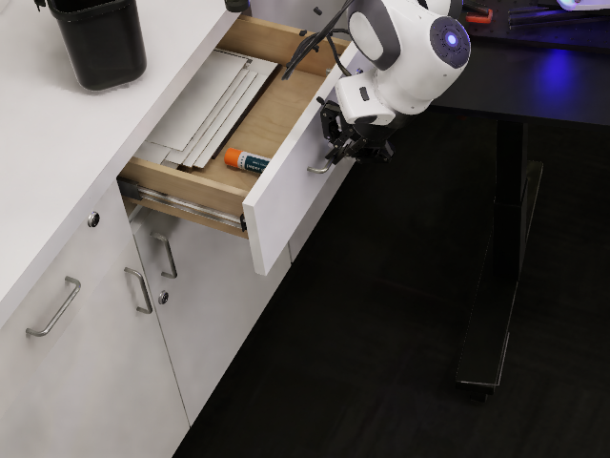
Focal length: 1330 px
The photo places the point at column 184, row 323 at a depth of 2.3 metres.
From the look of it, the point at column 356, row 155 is 2.0 metres from the camera.
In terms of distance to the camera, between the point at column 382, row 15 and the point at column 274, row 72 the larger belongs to the point at column 274, row 72.
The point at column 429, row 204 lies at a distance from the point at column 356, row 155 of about 1.0 metres.
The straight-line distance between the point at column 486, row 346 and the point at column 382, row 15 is 1.0 metres.
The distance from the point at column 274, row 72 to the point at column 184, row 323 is 0.5 metres.
